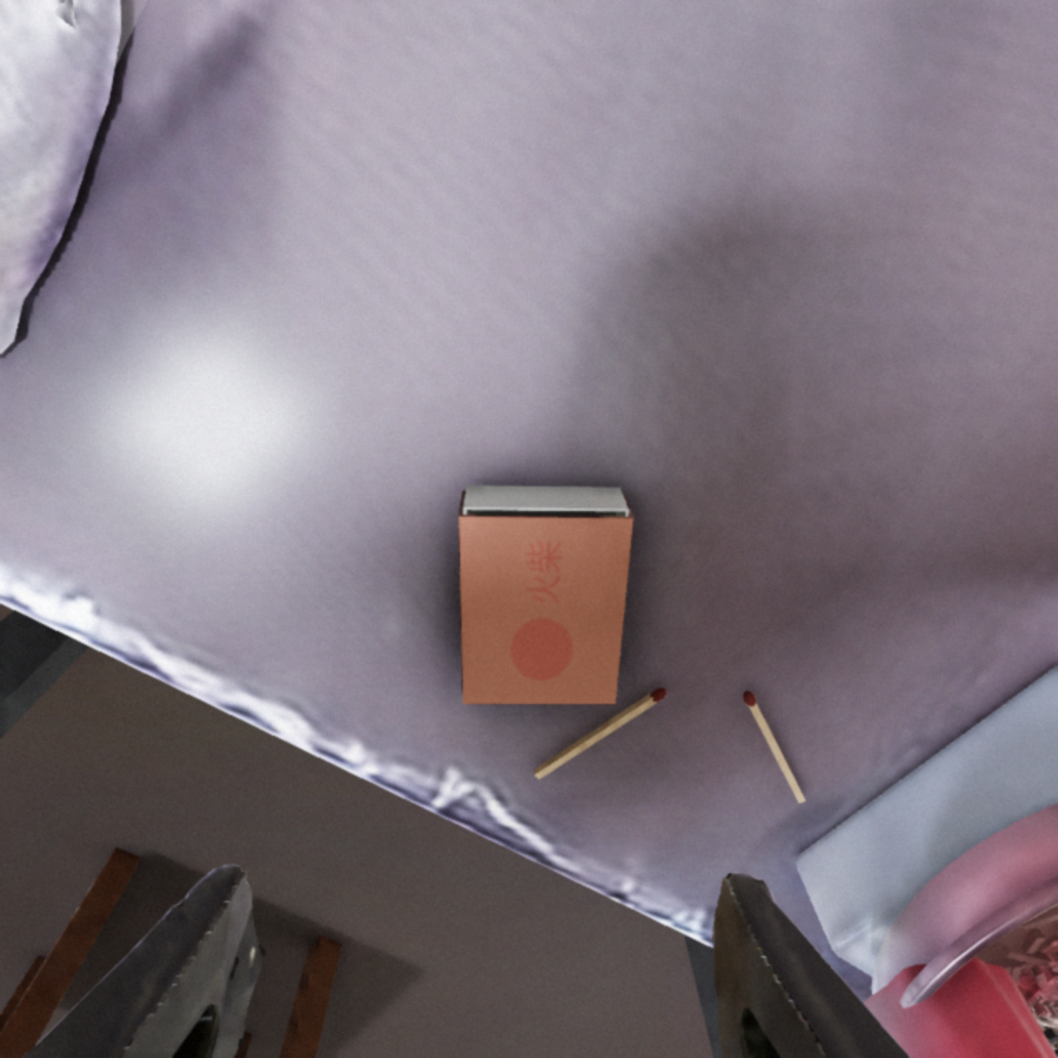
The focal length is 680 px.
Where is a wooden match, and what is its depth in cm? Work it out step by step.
Position in the image: (579, 748)
Opposite edges: (536, 776), (665, 690)
Apparent span = sqrt((665 - 536)^2 + (776 - 690)^2) = 155 px
Actual span ≈ 4.2 cm
Distance = focal length * actual span / apparent span = 680 * 4.2 / 155 = 18.4 cm
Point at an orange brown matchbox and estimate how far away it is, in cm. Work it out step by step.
Position in the image: (568, 593)
Opposite edges: (546, 486), (546, 703)
Apparent span = 703 - 486 = 217 px
Actual span ≈ 5.0 cm
Distance = focal length * actual span / apparent span = 680 * 5.0 / 217 = 15.7 cm
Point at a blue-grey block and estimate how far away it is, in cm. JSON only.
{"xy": [891, 860], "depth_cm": 17.5}
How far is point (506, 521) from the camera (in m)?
0.136
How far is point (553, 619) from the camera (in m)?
0.146
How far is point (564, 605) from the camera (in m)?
0.144
